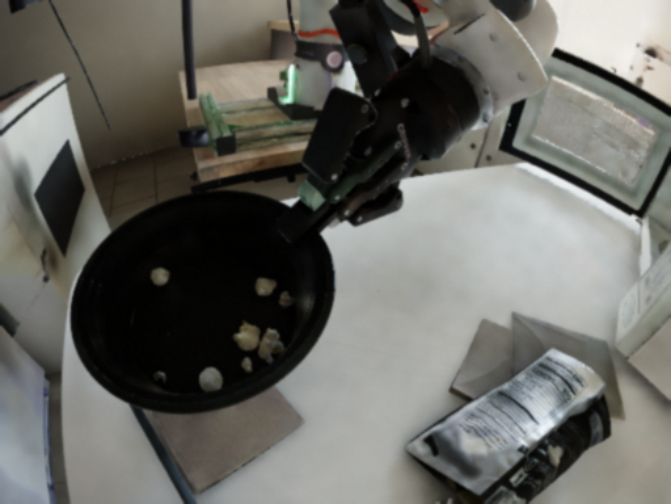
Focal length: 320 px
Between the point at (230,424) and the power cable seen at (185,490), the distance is 2.9 in.
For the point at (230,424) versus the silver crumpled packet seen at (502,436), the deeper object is the point at (230,424).
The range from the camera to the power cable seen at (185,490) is 5.9 in.
